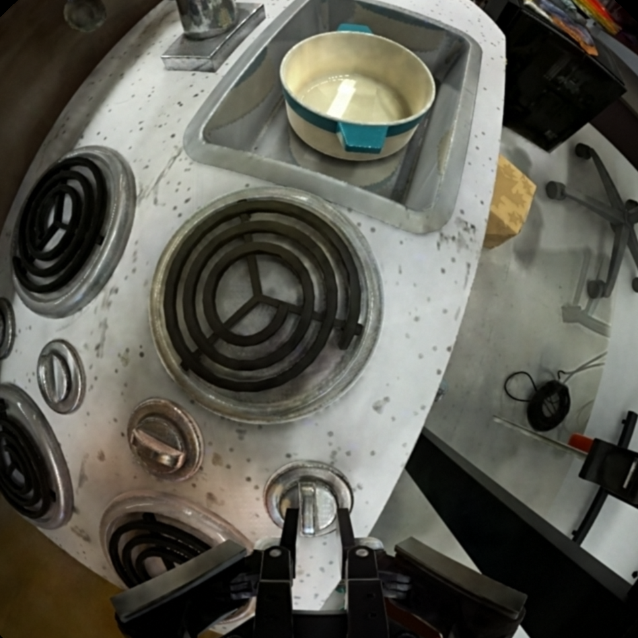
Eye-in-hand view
Does the cream pot at (x=345, y=86) fall at a range of less than 10 centimetres from the camera? nope
Checking: how far is the office chair at (x=619, y=218) from my camera right now (centimeters)? 65
Please report the distance between the lens and the hob knob at (x=57, y=374). (in centimeters) 15
